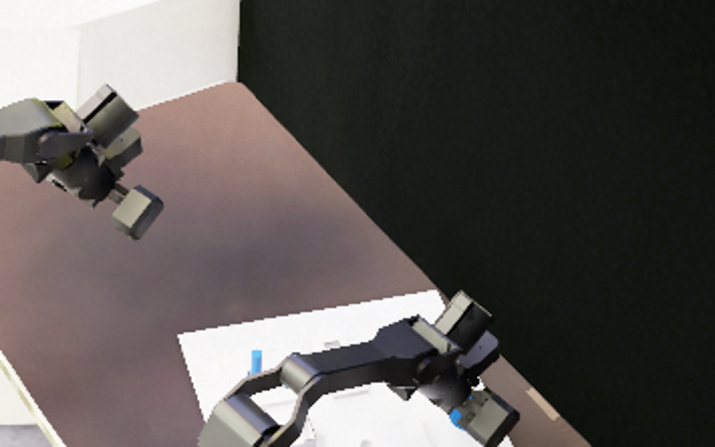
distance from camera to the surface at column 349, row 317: 2.40 m.
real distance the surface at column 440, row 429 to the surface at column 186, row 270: 0.46 m.
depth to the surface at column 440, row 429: 2.25 m.
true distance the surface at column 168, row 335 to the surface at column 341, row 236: 0.33 m.
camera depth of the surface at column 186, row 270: 2.45 m.
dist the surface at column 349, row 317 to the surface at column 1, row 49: 0.88 m.
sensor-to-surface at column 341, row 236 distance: 2.53 m.
